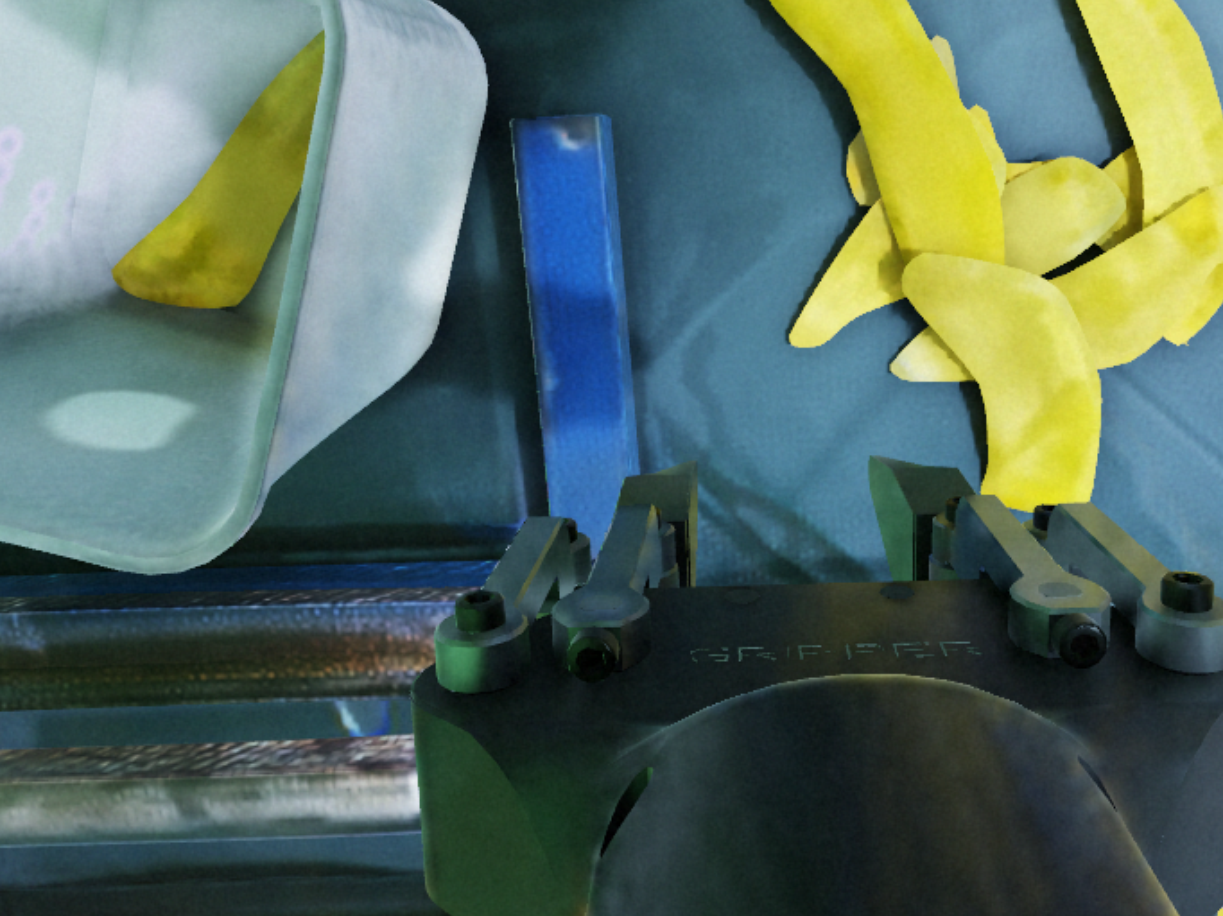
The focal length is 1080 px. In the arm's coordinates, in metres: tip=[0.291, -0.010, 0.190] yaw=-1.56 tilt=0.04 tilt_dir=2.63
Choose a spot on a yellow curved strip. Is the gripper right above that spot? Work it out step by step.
Yellow curved strip: at (1010, 316)
Going straight down, the gripper lands at: (772, 357)
Gap right in the picture ≈ 0.070 m
Gap up in the picture ≈ 0.016 m
Picture right, in the arm's axes = (cos(yaw), sin(yaw)) = (cos(-1.56), sin(-1.56)) = (0.011, -1.000)
Picture up, in the arm's axes = (-sin(yaw), cos(yaw)) = (1.000, 0.011)
Move = gap right × picture right + gap up × picture up = 0.070 × (0.011, -1.000) + 0.016 × (1.000, 0.011) = (0.017, -0.070) m
New position = tip + move = (0.291, -0.010) + (0.017, -0.070) = (0.308, -0.080) m
Length of the move = √(0.017² + (-0.070)²) = 0.072 m
Lined up (within 0.02 m)? 0.072 ≥ 0.02, so no
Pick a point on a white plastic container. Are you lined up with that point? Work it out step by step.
White plastic container: at (38, 45)
Going straight down, the gripper lands at: (772, 357)
Gap right in the picture ≈ -0.199 m
Gap up in the picture ≈ 0.098 m
Picture right, in the arm's axes = (cos(yaw), sin(yaw)) = (cos(-1.56), sin(-1.56)) = (0.011, -1.000)
Picture up, in the arm's axes = (-sin(yaw), cos(yaw)) = (1.000, 0.011)
Move = gap right × picture right + gap up × picture up = -0.199 × (0.011, -1.000) + 0.098 × (1.000, 0.011) = (0.096, 0.200) m
New position = tip + move = (0.291, -0.010) + (0.096, 0.200) = (0.387, 0.190) m
Length of the move = √(0.096² + 0.200²) = 0.222 m
Lined up (within 0.02 m)? 0.222 ≥ 0.02, so no
